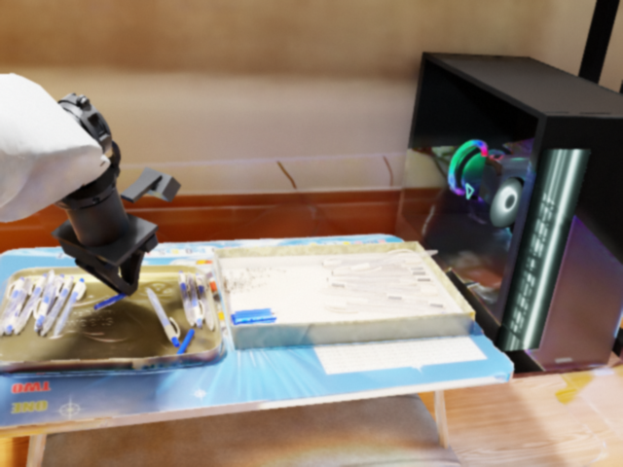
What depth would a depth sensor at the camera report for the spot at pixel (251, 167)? Approx. 150.8 centimetres.
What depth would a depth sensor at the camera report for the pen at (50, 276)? Approx. 93.0 centimetres.
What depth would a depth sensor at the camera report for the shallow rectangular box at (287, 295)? Approx. 98.0 centimetres.
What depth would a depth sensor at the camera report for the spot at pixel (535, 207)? Approx. 111.5 centimetres.
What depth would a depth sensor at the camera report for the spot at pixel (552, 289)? Approx. 119.5 centimetres.
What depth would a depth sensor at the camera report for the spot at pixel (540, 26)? Approx. 154.4 centimetres.
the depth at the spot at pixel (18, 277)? Approx. 94.0 centimetres.
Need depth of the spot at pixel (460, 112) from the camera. Approx. 151.3 centimetres.
